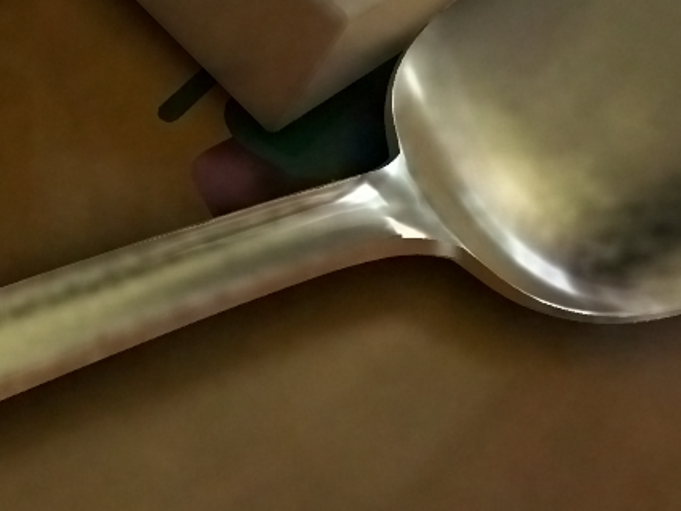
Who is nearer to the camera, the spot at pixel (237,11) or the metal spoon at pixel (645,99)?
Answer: The spot at pixel (237,11) is the nearer one.
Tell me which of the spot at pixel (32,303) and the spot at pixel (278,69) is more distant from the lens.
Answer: Farther: the spot at pixel (278,69)
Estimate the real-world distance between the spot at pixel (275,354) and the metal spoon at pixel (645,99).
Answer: Approximately 0.047 m.
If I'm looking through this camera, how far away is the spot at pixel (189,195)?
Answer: About 0.119 m from the camera.
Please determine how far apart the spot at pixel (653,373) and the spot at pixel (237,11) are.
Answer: Best guess: 0.046 m.
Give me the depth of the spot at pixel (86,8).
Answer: It's about 0.125 m away.
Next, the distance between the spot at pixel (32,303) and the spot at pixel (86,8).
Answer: Around 0.037 m.
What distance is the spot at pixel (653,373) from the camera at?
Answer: I'd estimate 0.130 m.
